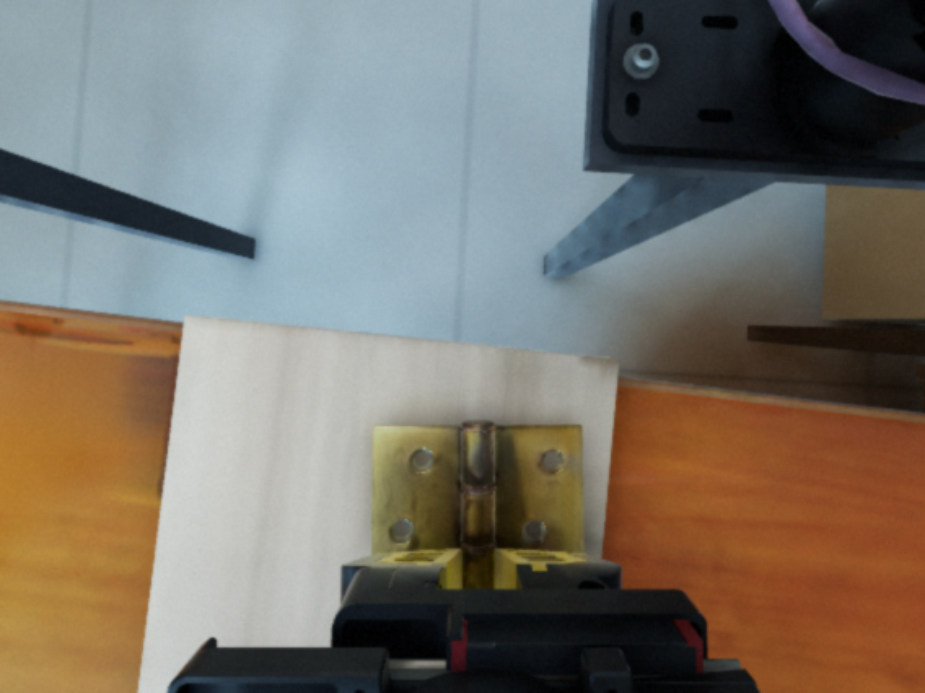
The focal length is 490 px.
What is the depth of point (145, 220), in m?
0.65
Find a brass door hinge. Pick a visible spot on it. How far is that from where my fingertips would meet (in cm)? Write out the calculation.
Where the fingertips would meet: at (478, 568), depth: about 17.5 cm
Brass door hinge: at (494, 495), depth: about 17.1 cm
Forward = object depth - fingertip depth = 17.1 - 17.5 = -0.4 cm
Right of the fingertips: about 0.6 cm
Down from the fingertips: about -2.8 cm
Straight-line distance = sqrt(forward^2 + right^2 + down^2) = sqrt((-0.4)^2 + 0.6^2 + (-2.8)^2) = 2.9 cm
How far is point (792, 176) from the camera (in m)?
0.22
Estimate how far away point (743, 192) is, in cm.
31.2
